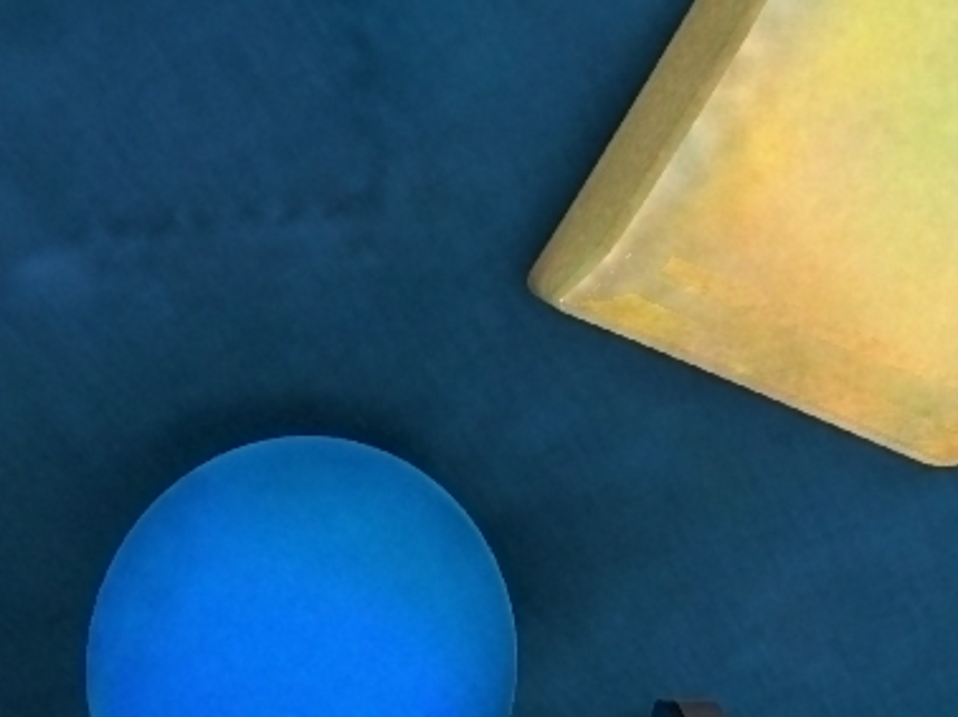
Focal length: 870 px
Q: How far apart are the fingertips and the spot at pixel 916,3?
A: 11.7 cm
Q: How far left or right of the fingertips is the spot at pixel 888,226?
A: 7.3 cm right
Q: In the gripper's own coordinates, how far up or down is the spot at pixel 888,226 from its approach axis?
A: 6.4 cm up
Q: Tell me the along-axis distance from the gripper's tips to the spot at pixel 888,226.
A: 2.0 cm
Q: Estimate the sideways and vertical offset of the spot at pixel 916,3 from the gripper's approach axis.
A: 7.1 cm right, then 9.1 cm up
